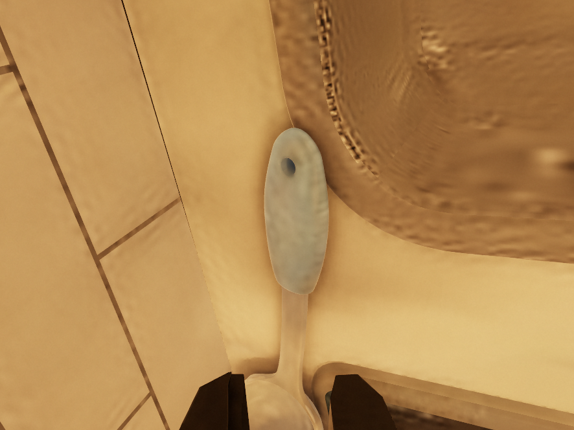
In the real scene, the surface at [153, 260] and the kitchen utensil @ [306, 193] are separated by 57 millimeters, point to point.
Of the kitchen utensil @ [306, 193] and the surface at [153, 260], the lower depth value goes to the kitchen utensil @ [306, 193].
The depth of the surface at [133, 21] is 125 millimeters.
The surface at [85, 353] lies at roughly 122 millimeters from the camera.
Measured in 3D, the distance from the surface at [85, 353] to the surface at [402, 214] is 90 millimeters.
